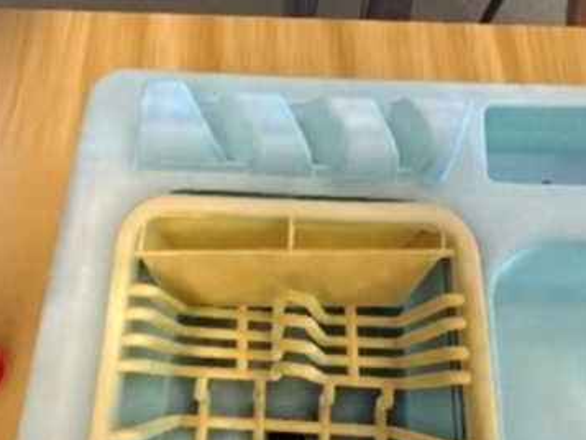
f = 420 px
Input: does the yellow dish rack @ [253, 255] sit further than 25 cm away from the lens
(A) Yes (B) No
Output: (B)
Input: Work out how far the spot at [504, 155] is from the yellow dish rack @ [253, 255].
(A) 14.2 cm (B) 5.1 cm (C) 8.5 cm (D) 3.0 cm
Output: (A)
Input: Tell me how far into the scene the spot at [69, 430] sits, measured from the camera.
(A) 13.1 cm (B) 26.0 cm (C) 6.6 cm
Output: (A)
